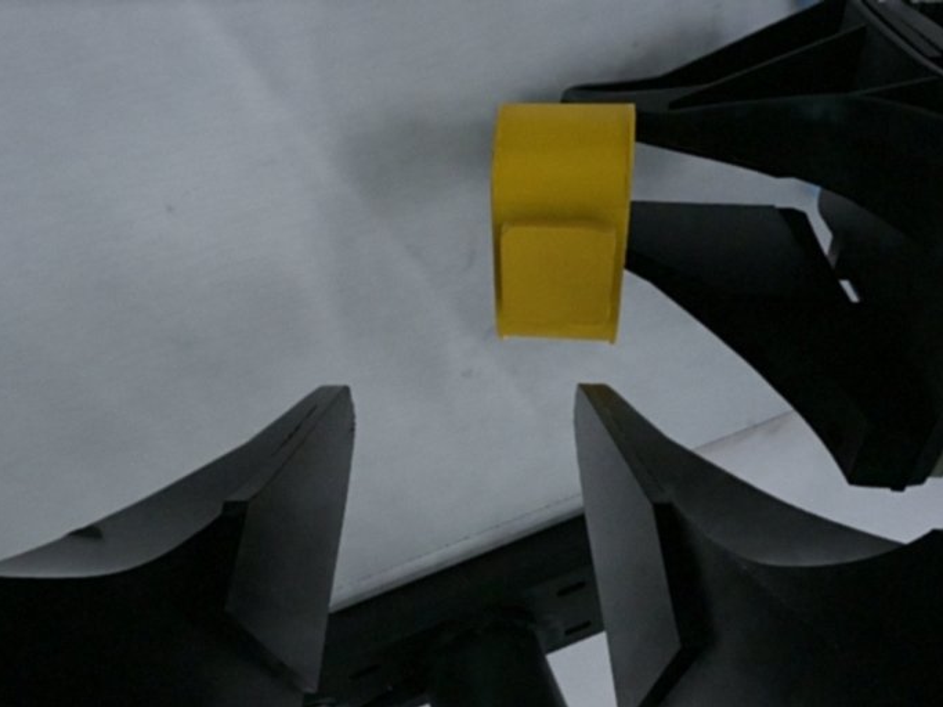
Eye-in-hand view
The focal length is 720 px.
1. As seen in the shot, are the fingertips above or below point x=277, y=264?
below
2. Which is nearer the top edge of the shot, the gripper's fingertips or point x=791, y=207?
point x=791, y=207
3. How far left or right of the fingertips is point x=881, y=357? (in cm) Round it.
10 centimeters right
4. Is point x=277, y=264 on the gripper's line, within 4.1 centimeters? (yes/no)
no
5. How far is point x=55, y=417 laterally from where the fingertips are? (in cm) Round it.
14 centimeters left
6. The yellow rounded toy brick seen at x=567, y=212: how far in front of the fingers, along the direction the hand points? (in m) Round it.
0.04 meters
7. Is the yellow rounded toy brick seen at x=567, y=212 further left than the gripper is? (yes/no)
no
